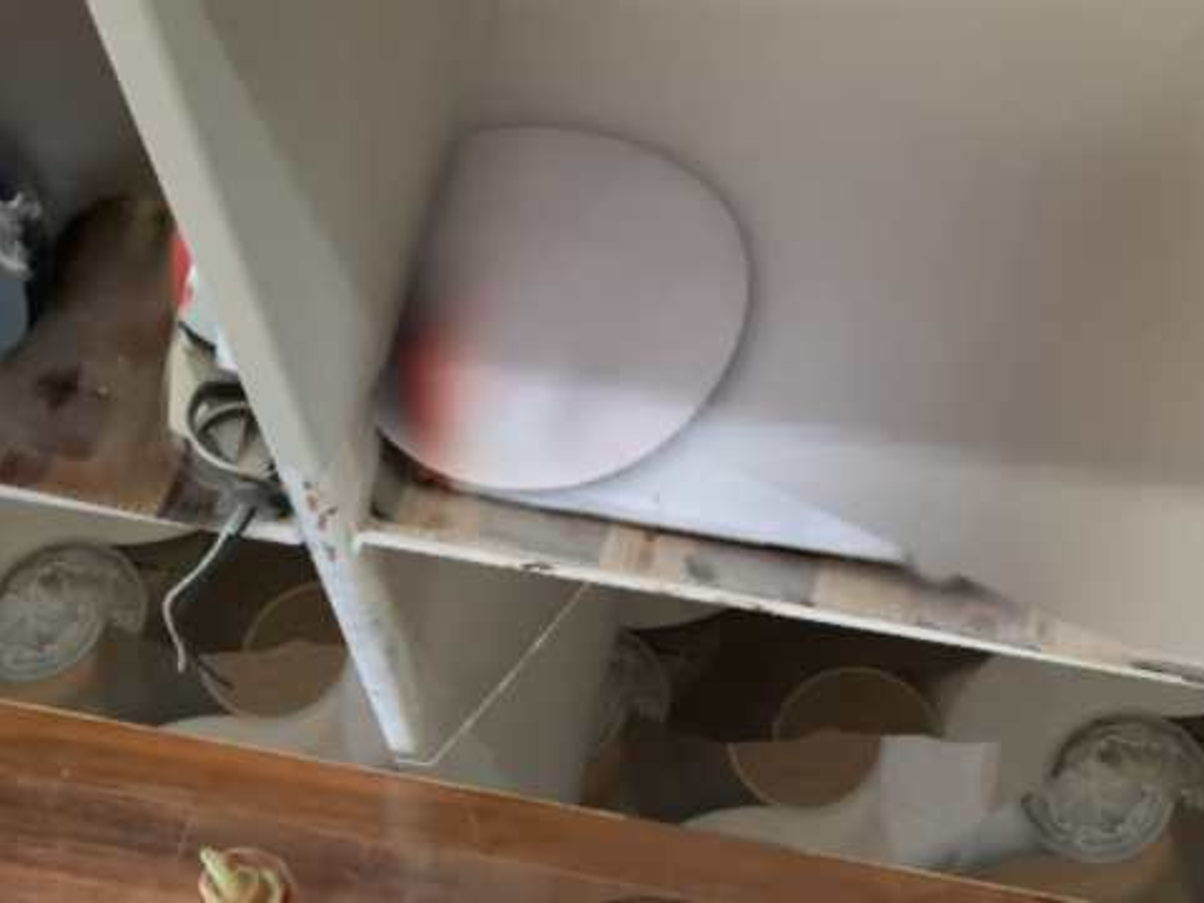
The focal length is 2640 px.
Edge to edge, how wide is the pale pinkish-white disc?
(a) 11.6 cm
(b) 3.2 cm
(c) 7.5 cm
(d) 4.9 cm

(a)

